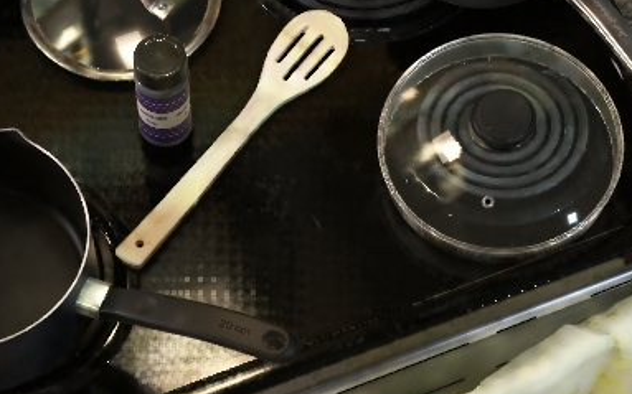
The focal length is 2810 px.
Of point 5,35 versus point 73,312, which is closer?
point 73,312

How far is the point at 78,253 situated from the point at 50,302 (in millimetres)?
51

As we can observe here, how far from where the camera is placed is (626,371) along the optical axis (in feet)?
7.86

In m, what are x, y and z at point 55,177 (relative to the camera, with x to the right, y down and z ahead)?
(-0.213, -0.016, 2.297)

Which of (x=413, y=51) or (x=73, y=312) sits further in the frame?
(x=413, y=51)

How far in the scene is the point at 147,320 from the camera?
2.21 m

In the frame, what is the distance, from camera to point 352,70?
2.44 metres

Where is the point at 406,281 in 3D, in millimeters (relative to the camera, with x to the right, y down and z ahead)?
(75, 70, 2332)

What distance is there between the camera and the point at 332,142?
7.875 ft

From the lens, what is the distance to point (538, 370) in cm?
235.4

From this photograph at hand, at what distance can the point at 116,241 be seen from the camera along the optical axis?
2.35 metres

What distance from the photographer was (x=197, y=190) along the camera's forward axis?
7.765ft

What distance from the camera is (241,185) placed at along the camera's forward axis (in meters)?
2.38

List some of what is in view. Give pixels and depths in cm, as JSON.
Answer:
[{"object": "shiny pot lid", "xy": [86, 32], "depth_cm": 243.9}, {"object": "black pot", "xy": [4, 304], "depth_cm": 230.4}, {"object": "slotted wooden spatula", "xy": [177, 200], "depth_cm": 236.2}, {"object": "purple spice jar", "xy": [174, 109], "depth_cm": 234.8}, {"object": "clear glass lid", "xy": [514, 180], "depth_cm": 231.9}]

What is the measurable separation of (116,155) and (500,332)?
14.14 inches

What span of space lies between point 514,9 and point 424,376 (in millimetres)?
341

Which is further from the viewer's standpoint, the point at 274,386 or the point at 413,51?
the point at 413,51

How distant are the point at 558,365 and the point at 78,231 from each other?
416mm
